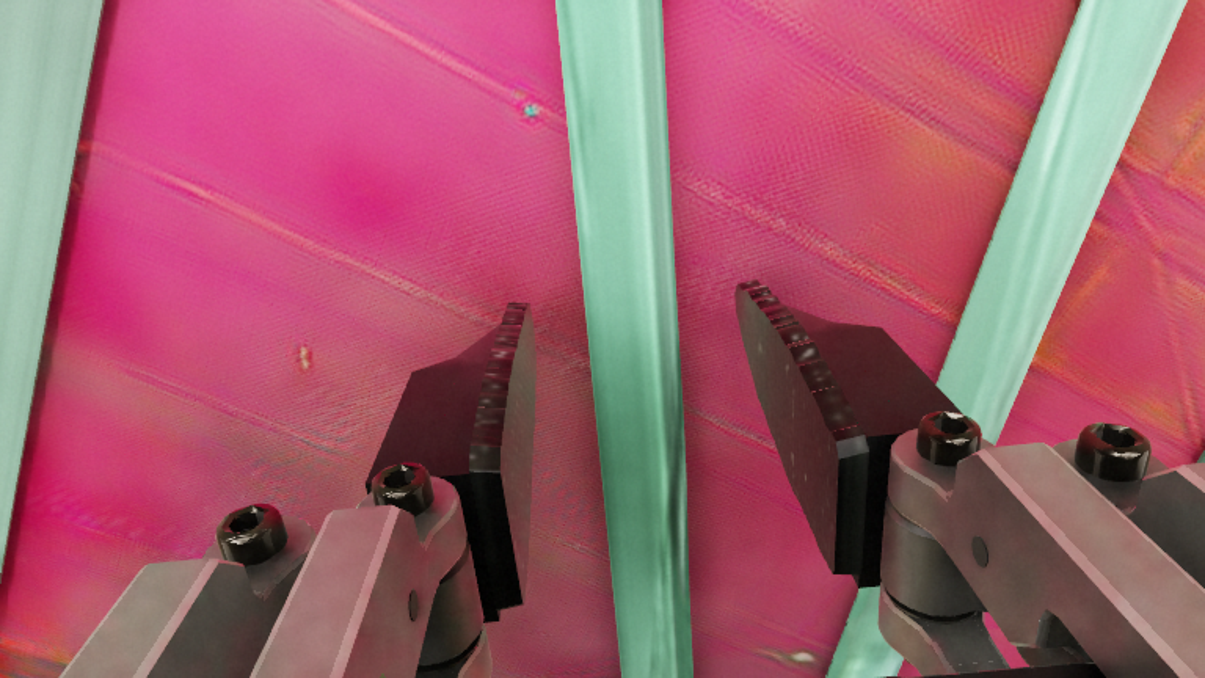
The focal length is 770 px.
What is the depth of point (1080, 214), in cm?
13.8
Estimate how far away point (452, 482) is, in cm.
7.9
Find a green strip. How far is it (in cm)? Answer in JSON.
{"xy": [625, 105], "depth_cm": 12.7}
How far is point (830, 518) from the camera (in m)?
0.084
